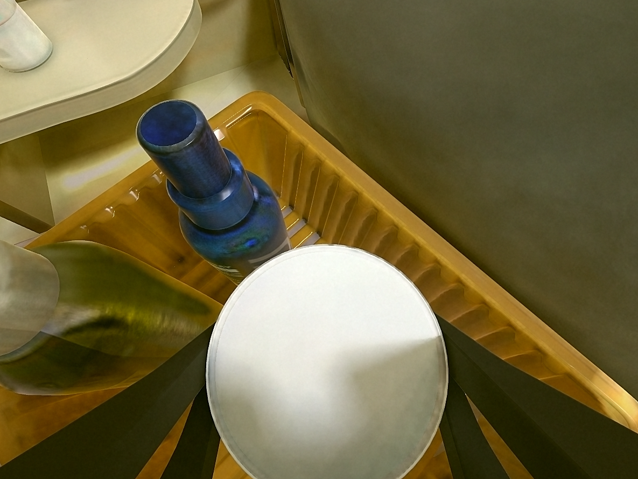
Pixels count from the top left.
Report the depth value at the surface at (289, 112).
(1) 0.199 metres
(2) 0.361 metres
1
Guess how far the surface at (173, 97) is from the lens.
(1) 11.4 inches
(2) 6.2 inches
1
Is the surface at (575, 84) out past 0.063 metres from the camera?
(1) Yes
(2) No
1
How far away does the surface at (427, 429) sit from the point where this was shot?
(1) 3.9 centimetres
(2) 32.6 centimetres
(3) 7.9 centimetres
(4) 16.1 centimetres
3
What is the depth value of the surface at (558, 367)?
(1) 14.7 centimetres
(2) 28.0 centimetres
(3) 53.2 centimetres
1
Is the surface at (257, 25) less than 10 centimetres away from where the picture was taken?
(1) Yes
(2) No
2
